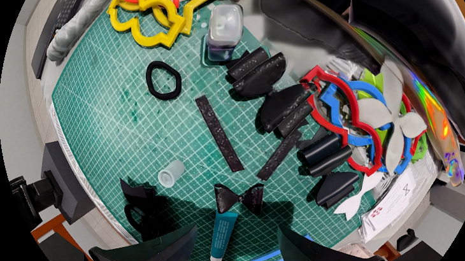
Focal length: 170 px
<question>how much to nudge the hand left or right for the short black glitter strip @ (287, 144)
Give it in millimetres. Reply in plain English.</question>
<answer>To be in line with the short black glitter strip @ (287, 144), the fingertips should slide 46 mm right.</answer>
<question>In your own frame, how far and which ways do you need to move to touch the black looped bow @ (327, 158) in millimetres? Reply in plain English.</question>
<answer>My fingers reach the black looped bow @ (327, 158) once I move 81 mm right, 43 mm up and 36 mm forward.</answer>
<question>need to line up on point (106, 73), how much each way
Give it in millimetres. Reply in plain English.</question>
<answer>You point straight at point (106, 73) after moving 160 mm left and 131 mm up.</answer>
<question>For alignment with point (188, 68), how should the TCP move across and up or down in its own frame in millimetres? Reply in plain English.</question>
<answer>Aligning the claw with point (188, 68) in the tool frame takes 47 mm left and 126 mm up.</answer>
